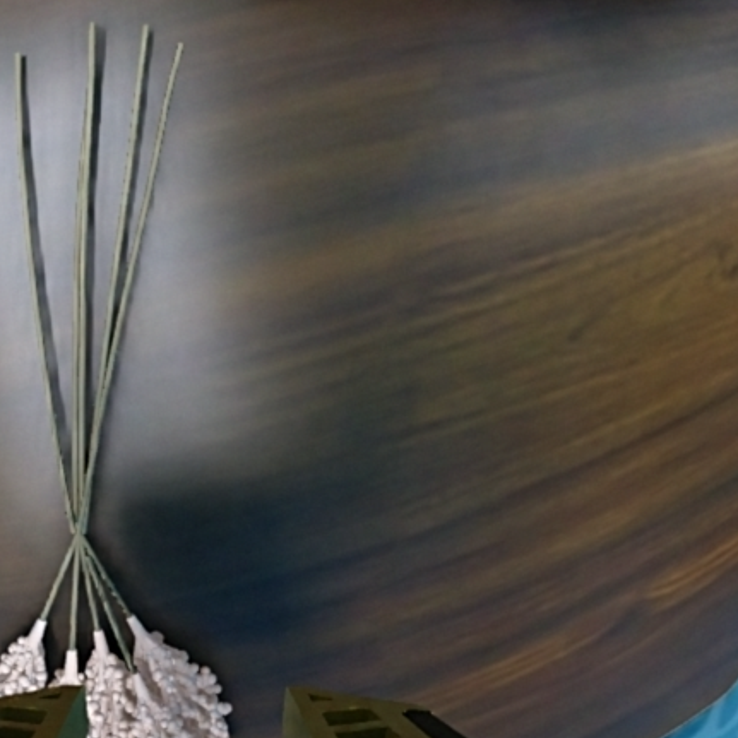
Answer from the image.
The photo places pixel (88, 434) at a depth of 18.6 cm.
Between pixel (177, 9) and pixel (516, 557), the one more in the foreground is pixel (177, 9).
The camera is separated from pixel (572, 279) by 22.5 cm.
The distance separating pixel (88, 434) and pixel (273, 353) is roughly 6.7 cm.
